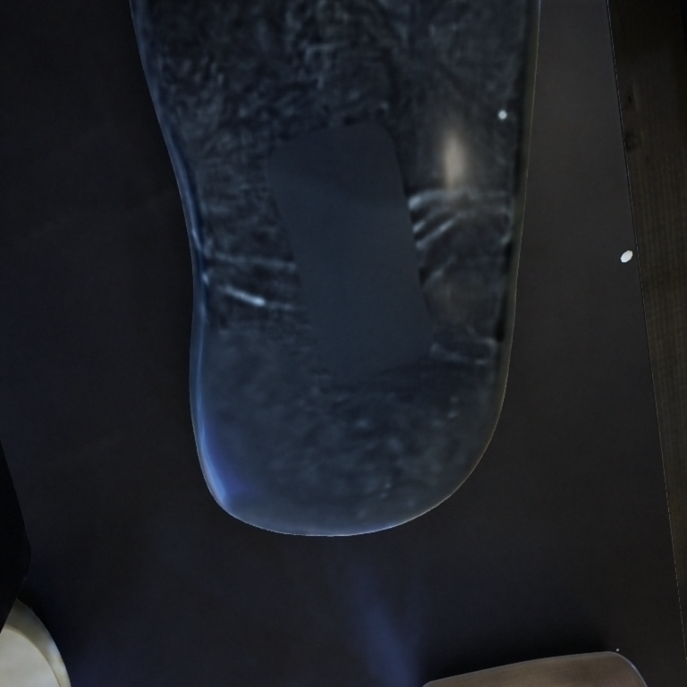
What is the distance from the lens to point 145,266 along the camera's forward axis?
7.55 inches

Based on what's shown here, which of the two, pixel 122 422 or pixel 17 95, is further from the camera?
pixel 122 422

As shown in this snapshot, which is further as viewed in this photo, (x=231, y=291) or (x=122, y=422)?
(x=122, y=422)

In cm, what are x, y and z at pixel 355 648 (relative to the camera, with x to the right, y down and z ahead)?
(0.4, 10.9, 27.6)

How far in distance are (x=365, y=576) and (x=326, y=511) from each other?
3.30 inches

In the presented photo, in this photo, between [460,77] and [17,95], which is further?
[17,95]

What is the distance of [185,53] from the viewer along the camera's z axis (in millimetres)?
131

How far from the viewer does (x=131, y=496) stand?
0.741 feet

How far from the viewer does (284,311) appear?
153mm

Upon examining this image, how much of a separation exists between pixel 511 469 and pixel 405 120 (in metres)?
0.143

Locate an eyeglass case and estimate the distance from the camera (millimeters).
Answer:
(309, 423), 167 millimeters

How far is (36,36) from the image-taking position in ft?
0.533

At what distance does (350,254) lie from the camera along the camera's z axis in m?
0.146

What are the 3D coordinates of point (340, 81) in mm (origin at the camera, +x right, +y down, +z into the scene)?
(-1, -45, 131)

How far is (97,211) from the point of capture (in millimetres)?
183

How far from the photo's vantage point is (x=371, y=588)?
262 millimetres

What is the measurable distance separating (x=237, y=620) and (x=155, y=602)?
0.029 m

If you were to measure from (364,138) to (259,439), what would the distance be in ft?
0.234
